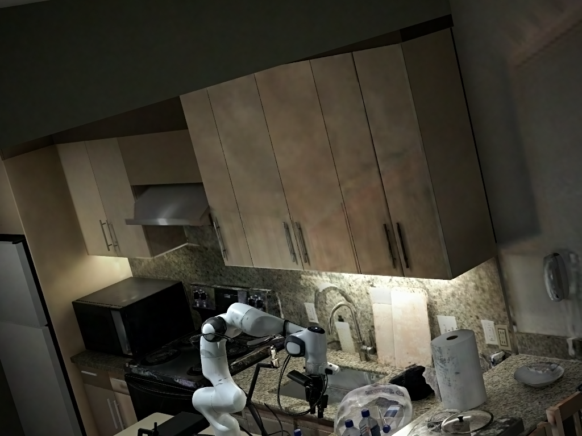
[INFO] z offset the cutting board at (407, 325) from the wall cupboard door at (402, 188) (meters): 0.64
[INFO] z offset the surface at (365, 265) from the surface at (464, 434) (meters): 0.84
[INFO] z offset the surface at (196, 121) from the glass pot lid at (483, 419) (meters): 1.41
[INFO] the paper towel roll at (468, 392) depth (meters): 4.03
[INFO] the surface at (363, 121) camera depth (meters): 4.26
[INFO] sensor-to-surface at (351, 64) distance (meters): 4.21
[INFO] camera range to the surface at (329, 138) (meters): 4.45
